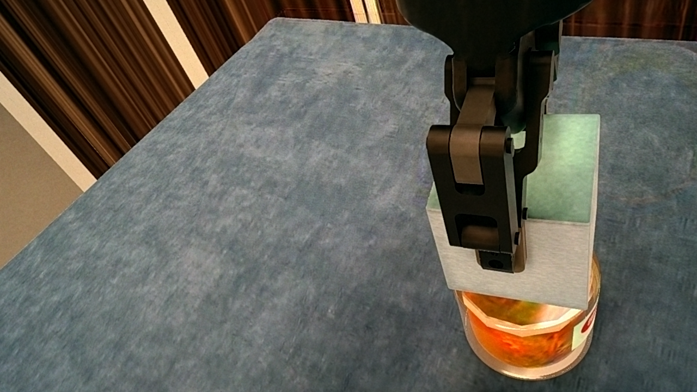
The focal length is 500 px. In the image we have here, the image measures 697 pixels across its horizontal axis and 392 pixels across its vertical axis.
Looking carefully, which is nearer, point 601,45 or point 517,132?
point 517,132

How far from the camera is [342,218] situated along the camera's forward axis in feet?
1.52

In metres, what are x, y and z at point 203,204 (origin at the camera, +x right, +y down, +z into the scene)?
(-0.154, 0.010, 0.535)

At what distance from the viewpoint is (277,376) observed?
0.37 metres

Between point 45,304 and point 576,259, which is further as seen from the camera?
point 45,304

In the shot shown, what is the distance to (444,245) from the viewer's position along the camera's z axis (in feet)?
0.83

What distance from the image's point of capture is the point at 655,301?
331 mm

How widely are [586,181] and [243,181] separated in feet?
1.28

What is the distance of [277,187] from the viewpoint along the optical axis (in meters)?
0.52

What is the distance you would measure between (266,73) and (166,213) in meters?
0.26

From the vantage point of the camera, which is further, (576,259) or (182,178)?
(182,178)

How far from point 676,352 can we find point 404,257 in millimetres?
192

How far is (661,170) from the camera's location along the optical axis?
401mm

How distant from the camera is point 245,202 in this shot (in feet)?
1.70

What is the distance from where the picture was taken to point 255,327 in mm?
407

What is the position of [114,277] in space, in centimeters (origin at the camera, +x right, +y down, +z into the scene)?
(-23.1, 8.0, 49.6)

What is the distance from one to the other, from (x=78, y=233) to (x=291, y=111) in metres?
0.28
